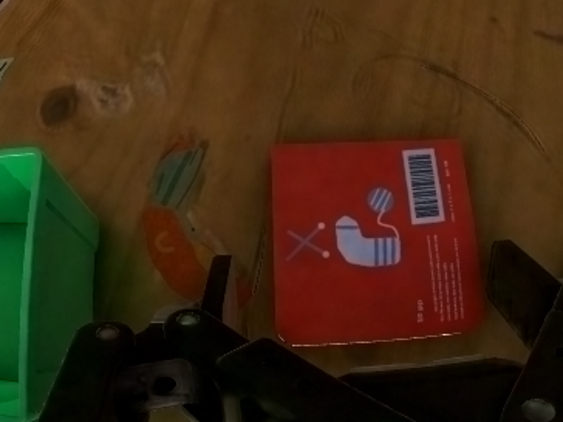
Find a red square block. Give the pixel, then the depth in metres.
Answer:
[407,263], 0.155 metres

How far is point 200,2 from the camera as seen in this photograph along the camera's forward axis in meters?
0.214

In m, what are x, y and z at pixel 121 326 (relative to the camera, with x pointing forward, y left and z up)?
(0.103, 0.036, -0.027)

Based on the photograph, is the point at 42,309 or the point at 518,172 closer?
the point at 42,309

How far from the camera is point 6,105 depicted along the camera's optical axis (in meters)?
0.199

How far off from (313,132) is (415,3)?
89mm

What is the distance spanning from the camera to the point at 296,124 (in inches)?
7.62

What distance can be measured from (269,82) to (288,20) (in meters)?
0.035

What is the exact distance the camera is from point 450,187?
16.3 centimetres

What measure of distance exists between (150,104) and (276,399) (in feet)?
0.505

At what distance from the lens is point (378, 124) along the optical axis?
0.634 feet

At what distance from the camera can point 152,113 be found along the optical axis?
0.643 feet

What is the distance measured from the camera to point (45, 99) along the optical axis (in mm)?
199

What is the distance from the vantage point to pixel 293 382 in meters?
0.079

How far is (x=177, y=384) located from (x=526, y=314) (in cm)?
9.9

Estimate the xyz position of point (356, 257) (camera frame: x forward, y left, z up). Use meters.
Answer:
(0.156, -0.025, -0.015)

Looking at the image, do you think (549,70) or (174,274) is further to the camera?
(549,70)

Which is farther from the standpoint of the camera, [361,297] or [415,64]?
[415,64]
